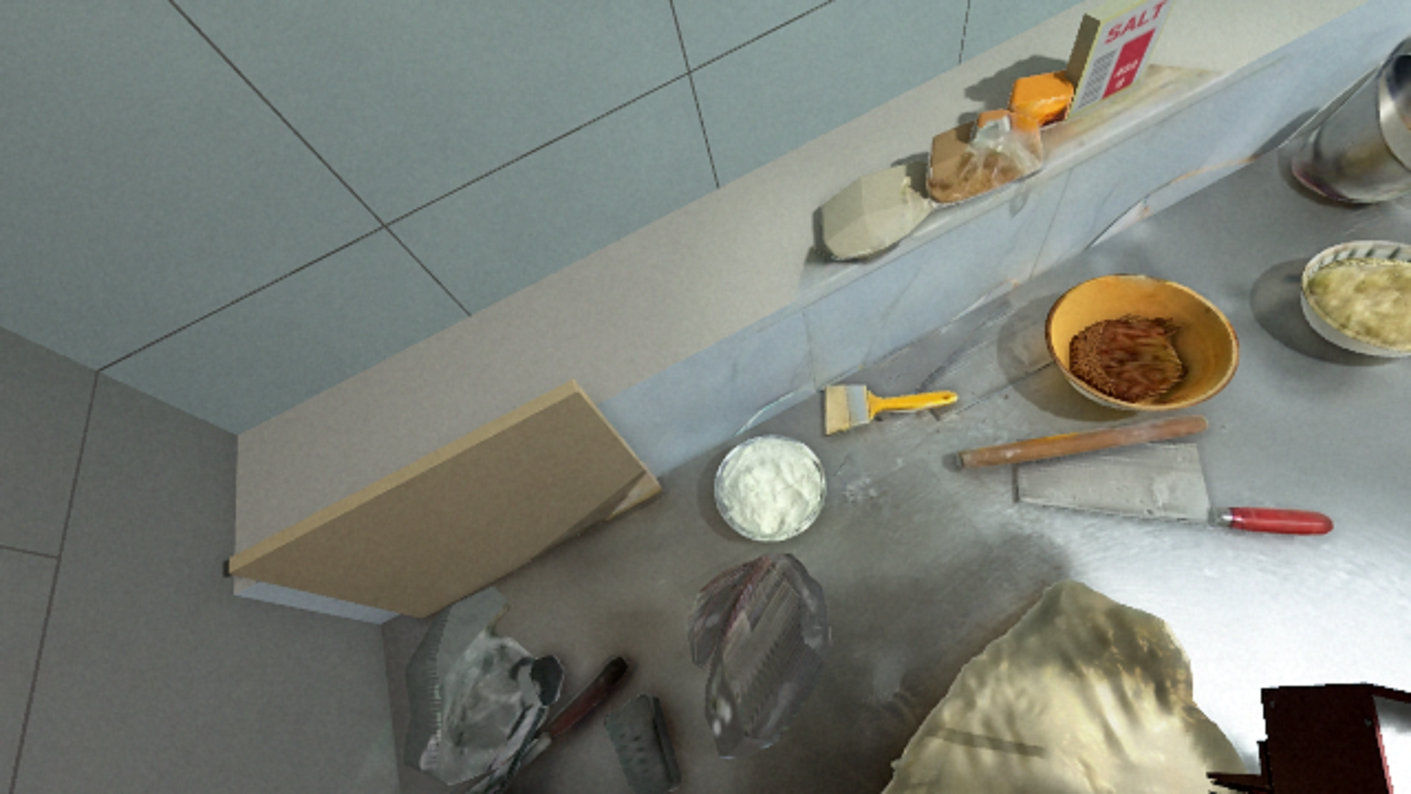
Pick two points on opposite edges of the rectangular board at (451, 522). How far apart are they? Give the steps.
Actual size ≈ 41.5 cm
Edge pixels: (316, 593), (619, 435)
Apparent size = √((619 − 316)² + (593 − 435)²) = 342 px
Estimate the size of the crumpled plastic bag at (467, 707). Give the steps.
Actual size ≈ 21.6 cm
Edge pixels: (430, 624), (496, 769)
Apparent size = √((496 − 430)² + (769 − 624)²) = 159 px
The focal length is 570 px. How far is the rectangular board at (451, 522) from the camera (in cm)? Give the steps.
Distance = focal length × actual size ÷ apparent size = 570 × 41.5 ÷ 342 = 69.2 cm
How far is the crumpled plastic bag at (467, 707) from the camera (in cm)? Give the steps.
Distance = focal length × actual size ÷ apparent size = 570 × 21.6 ÷ 159 = 77.4 cm
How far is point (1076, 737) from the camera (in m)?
0.540
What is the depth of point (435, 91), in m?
0.582
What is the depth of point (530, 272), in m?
0.800
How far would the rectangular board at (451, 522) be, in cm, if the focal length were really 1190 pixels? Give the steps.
Distance = focal length × actual size ÷ apparent size = 1190 × 41.5 ÷ 342 = 144.4 cm
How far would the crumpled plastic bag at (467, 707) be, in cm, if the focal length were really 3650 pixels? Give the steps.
Distance = focal length × actual size ÷ apparent size = 3650 × 21.6 ÷ 159 = 495.8 cm
